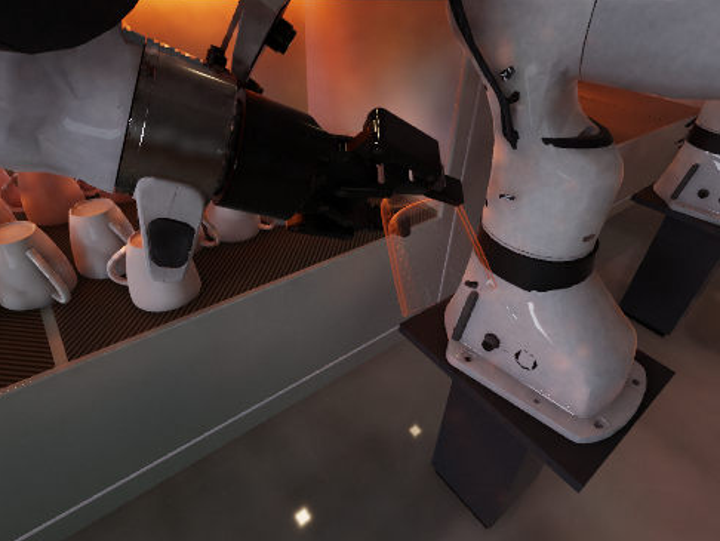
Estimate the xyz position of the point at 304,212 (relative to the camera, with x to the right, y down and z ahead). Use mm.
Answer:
(-41, -45, 332)

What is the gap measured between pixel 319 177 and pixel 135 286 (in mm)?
331

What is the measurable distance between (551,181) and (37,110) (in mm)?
324

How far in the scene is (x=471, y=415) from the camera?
51.4 centimetres

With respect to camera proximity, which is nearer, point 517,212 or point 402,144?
point 402,144

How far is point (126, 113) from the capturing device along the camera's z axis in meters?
0.21

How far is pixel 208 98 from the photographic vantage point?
223 mm

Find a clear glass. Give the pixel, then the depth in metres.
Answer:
[418, 240], 0.308 metres

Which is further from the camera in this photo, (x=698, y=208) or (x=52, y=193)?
(x=698, y=208)

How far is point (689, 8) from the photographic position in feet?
0.75

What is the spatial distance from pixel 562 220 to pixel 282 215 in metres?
0.23

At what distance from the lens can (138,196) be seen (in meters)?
0.23

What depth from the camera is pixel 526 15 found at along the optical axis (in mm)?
282

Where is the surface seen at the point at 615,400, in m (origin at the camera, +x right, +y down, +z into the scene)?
(0.253, 0.128, 0.403)

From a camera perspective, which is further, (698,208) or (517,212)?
(698,208)

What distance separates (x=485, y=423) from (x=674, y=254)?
1.999 ft

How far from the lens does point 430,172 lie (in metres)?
0.28

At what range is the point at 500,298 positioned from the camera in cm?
40.1
